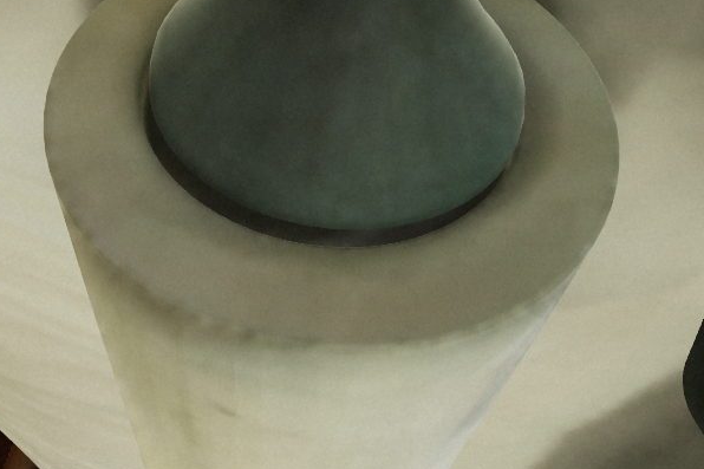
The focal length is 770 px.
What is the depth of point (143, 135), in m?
0.080
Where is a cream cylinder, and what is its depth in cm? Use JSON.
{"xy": [252, 256], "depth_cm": 7.1}
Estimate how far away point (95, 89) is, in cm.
8.4
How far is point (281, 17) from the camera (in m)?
0.067
